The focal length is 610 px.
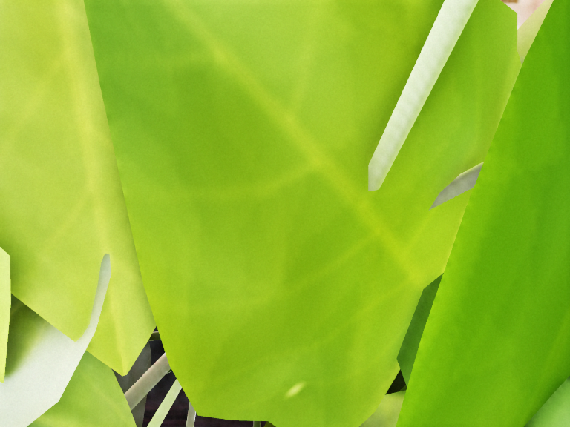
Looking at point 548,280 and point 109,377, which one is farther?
point 109,377

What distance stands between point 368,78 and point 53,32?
0.090 ft

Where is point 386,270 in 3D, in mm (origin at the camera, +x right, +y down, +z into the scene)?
(8, 5, 50)

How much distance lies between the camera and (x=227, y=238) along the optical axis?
0.107ft

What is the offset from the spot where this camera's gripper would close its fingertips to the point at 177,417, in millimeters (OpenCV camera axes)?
(-36, 47, 94)

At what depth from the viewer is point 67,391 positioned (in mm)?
62

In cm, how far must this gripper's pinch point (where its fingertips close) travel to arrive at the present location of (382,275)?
6.5

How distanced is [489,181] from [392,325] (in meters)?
0.024

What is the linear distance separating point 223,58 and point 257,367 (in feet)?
0.070

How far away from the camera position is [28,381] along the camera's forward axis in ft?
0.142

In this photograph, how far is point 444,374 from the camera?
40 mm

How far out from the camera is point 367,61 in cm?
3.3

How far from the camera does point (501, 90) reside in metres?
0.043

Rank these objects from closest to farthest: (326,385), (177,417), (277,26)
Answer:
(277,26), (326,385), (177,417)

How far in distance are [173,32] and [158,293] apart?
1.4cm

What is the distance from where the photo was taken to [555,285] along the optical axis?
42mm

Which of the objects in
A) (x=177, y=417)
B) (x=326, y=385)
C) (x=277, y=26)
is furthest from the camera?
(x=177, y=417)

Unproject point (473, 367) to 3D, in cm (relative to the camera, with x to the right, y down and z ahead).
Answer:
(1.3, 1.0, 4.1)

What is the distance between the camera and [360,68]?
0.108ft

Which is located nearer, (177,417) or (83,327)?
(83,327)

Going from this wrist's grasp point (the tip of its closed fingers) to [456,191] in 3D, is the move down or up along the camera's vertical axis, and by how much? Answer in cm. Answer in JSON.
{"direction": "up", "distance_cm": 2.4}

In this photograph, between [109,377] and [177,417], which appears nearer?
[109,377]

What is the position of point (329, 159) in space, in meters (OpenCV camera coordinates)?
(0.003, -0.003, 0.038)

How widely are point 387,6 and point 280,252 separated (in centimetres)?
1.5

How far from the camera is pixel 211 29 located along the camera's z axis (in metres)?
0.028

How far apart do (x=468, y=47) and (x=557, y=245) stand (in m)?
0.014

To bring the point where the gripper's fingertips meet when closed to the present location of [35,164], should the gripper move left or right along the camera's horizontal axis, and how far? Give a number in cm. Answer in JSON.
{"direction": "left", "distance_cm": 1.7}
